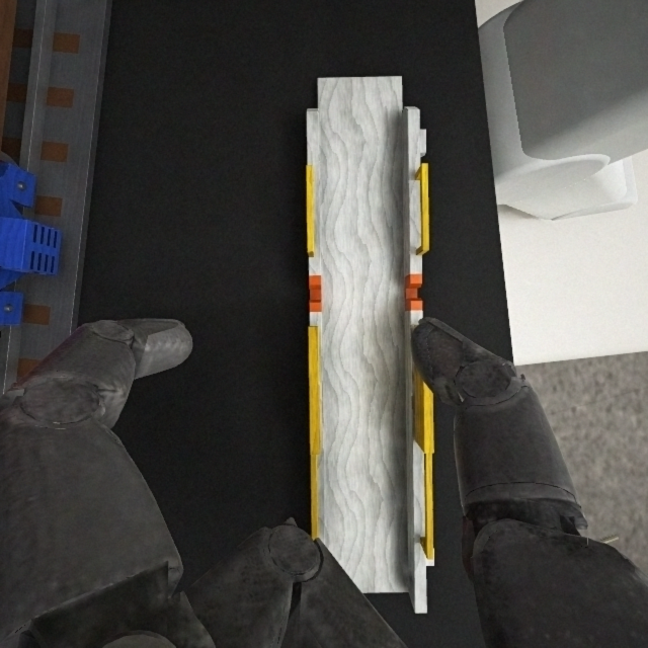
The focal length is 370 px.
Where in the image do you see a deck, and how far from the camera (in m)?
(375, 499), 0.196 m

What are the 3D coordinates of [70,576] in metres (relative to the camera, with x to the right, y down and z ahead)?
(-0.031, 0.030, 0.044)

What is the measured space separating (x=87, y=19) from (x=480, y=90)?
213mm

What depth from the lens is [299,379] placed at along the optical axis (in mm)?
200

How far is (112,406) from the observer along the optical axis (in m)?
0.079

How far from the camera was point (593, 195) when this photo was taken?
1.654ft

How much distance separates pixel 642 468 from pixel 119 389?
1.170m

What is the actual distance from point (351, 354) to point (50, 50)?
8.91 inches

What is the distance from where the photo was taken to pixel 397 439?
7.70 inches

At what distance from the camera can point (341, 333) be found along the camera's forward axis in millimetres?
196

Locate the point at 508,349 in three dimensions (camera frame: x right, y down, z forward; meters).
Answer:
(0.100, 0.014, 0.200)

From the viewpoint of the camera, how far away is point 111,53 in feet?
0.657

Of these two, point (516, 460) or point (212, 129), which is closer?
point (516, 460)

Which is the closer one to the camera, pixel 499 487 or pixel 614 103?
pixel 499 487

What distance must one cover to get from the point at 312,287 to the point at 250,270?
40mm

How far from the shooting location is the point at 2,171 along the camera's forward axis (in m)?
0.164

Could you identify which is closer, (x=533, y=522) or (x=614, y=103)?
(x=533, y=522)

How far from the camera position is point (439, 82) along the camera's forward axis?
199mm
